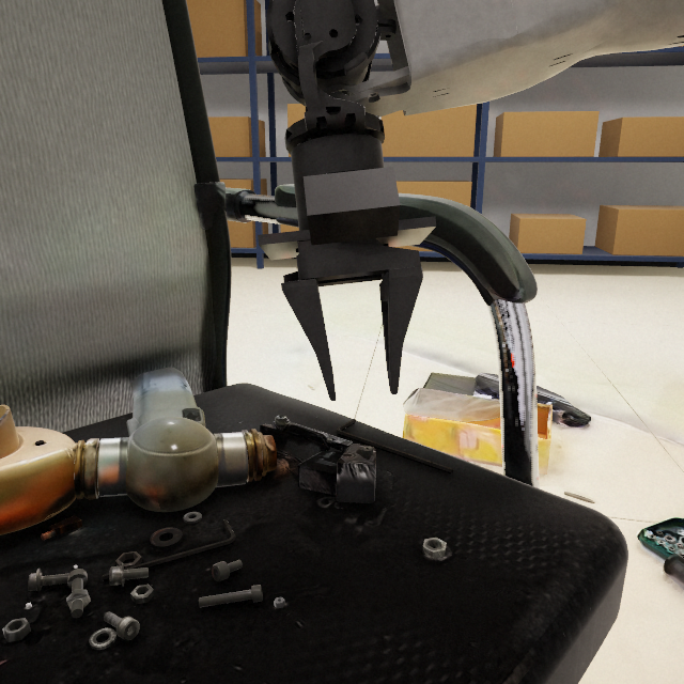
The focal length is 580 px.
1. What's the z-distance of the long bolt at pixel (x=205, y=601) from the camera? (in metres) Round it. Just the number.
0.31
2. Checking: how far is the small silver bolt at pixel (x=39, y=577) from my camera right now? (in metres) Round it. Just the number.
0.32
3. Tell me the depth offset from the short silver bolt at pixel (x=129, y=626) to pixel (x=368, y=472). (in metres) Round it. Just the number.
0.11
